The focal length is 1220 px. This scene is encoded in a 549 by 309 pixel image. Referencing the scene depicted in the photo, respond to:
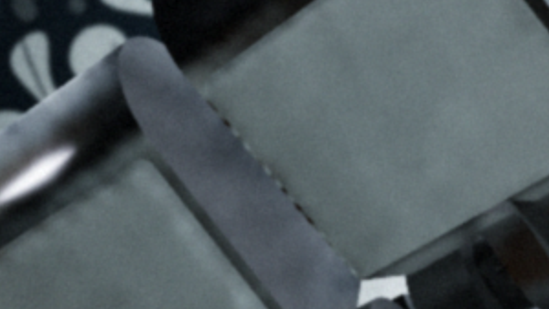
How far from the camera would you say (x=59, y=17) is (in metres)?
0.25

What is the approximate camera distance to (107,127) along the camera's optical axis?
109mm

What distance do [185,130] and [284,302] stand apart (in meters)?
0.02

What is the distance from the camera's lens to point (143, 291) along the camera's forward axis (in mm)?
112

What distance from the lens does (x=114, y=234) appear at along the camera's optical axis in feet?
0.36

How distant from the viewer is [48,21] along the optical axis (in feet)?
0.81

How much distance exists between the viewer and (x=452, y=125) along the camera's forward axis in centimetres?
10.2

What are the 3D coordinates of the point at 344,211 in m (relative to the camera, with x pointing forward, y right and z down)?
(0.108, 0.006, 0.005)

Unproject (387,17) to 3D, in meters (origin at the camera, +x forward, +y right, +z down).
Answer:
(0.099, 0.009, -0.011)

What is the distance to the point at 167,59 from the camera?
11.8 cm

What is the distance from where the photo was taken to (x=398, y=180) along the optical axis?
105mm

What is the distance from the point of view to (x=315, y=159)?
10.6cm

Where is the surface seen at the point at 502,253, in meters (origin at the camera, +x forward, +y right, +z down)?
(0.118, 0.021, 0.009)
